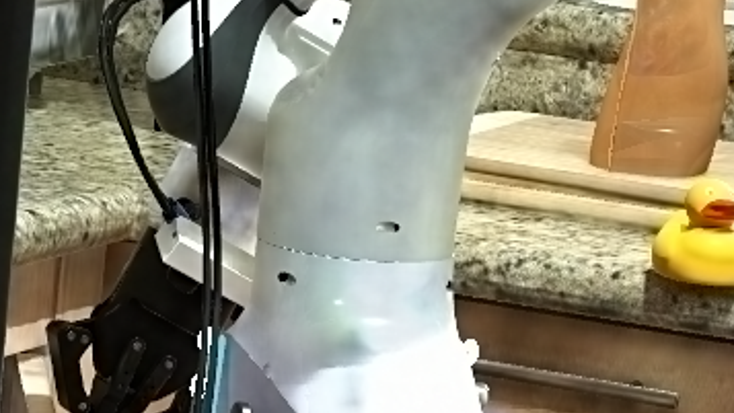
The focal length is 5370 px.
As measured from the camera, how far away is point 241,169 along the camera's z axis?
342.7cm

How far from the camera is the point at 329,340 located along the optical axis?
2908 millimetres

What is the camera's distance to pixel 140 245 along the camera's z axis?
11.335 feet

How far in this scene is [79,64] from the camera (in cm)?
423.6

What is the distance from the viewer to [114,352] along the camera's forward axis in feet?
11.313

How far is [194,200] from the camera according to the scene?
3.430 meters

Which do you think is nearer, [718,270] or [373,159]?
[373,159]

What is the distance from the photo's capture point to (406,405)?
288.2cm

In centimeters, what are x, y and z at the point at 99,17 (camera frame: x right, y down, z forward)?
(-20.4, -14.4, 409.6)

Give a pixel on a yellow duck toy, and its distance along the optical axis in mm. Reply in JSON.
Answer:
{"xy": [693, 243], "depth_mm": 3527}

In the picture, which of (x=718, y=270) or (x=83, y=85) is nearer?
(x=718, y=270)

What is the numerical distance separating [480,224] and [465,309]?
0.246ft

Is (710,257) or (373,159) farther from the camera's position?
(710,257)

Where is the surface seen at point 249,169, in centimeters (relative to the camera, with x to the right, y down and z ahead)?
(-7.3, -2.3, 336.1)

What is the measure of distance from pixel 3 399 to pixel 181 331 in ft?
0.853

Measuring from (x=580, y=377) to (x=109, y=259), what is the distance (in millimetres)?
363

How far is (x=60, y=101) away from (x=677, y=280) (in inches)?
28.79

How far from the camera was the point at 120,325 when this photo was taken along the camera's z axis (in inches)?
135.69
